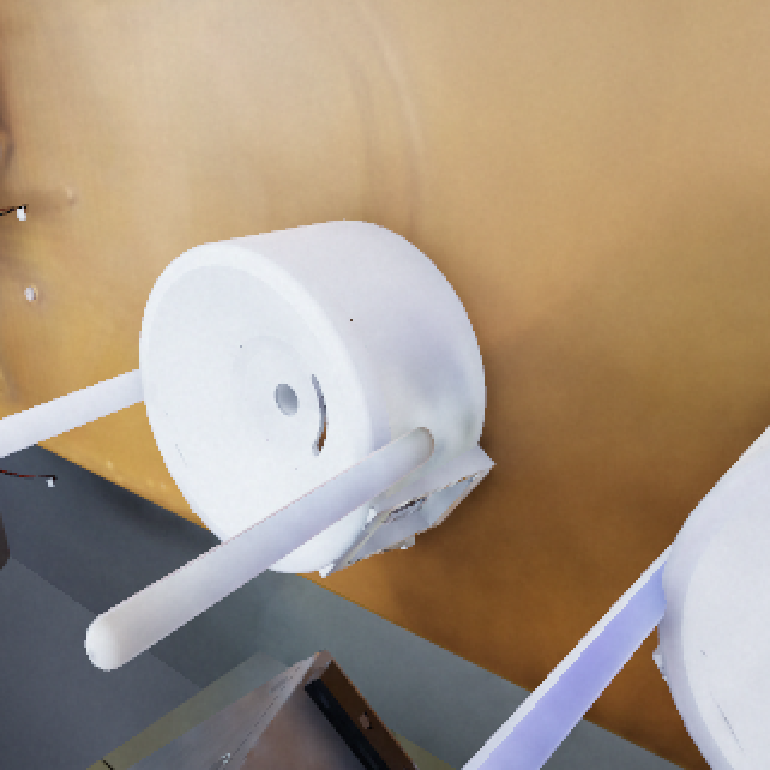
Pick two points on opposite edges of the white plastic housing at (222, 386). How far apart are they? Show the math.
Real span: about 9.8 cm
Opposite edges: (160, 274), (327, 575)
Span in the image = sqrt((327 - 160)^2 + (575 - 274)^2) = 344 px
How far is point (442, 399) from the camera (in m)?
0.211
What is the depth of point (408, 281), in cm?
21.4
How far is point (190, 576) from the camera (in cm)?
14.5
